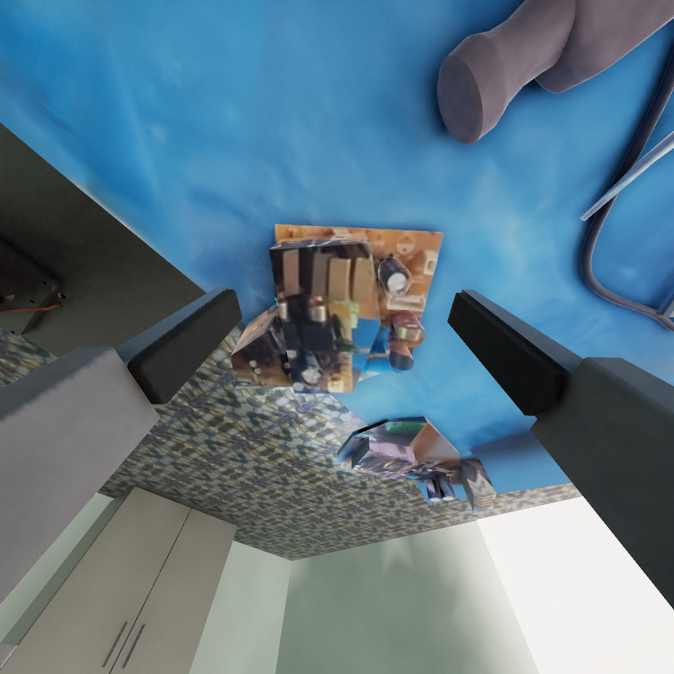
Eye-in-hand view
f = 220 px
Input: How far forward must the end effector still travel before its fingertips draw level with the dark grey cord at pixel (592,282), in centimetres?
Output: approx. 4.4 centimetres
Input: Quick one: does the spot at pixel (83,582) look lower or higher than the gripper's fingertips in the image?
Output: lower
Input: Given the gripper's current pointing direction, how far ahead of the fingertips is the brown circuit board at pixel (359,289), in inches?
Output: approx. 0.8 inches
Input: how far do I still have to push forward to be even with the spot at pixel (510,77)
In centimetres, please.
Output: approx. 2.2 centimetres
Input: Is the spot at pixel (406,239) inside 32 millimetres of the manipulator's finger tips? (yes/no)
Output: no
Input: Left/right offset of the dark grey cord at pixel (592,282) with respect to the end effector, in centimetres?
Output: 13.6 centimetres to the right
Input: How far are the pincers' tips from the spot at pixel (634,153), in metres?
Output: approx. 0.138 metres
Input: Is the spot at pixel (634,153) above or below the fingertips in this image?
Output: above
